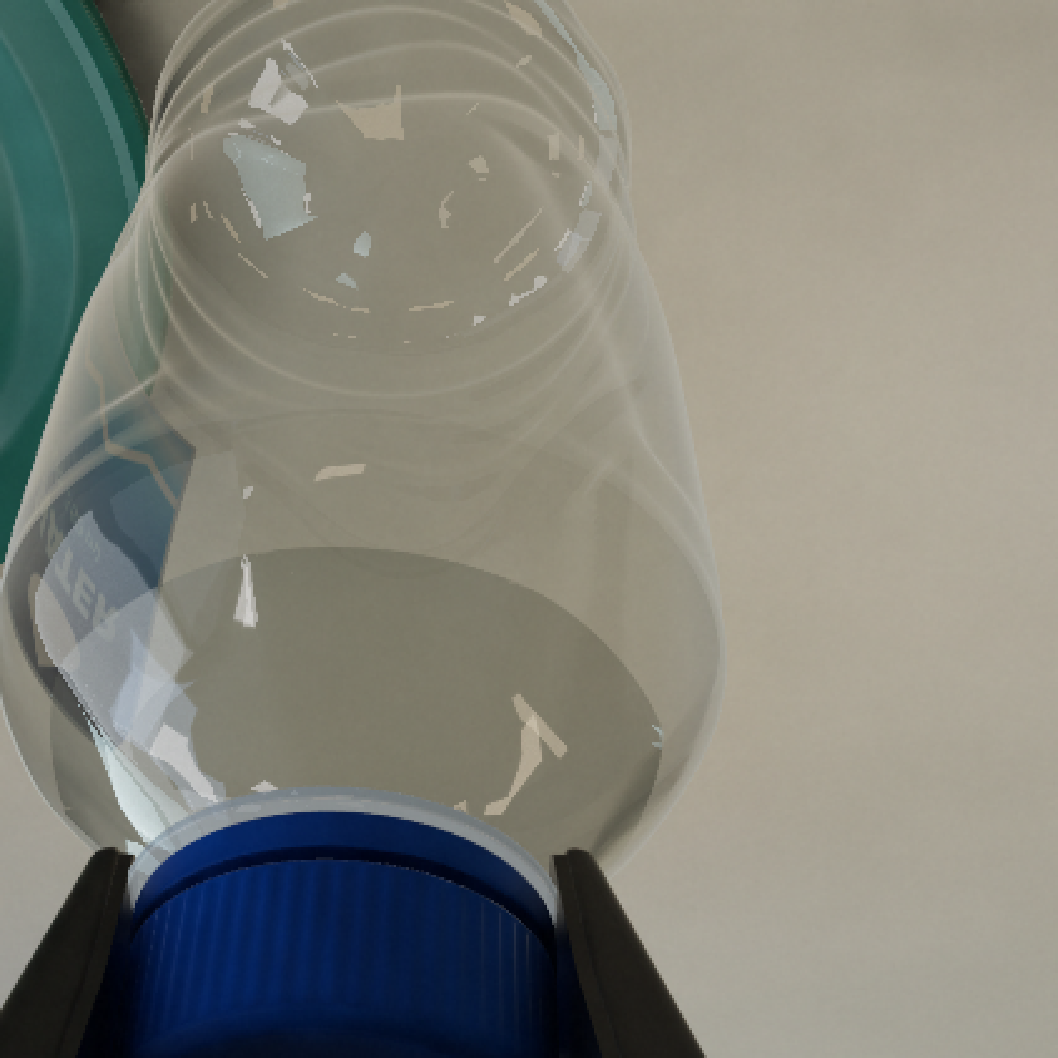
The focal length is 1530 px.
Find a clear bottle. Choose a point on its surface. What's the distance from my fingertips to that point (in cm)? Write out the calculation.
Where the fingertips would meet: pixel (359, 916), depth: about 11.3 cm
Clear bottle: pixel (246, 475), depth: about 10.6 cm
Ahead = object depth - fingertip depth = 10.6 - 11.3 = -0.7 cm
Right of the fingertips: about -0.8 cm
Down from the fingertips: about -3.2 cm
Distance = sqrt(ahead^2 + right^2 + down^2) = sqrt((-0.7)^2 + (-0.8)^2 + (-3.2)^2) = 3.4 cm
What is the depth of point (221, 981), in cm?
9.3
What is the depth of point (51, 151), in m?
0.231
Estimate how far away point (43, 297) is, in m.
0.251
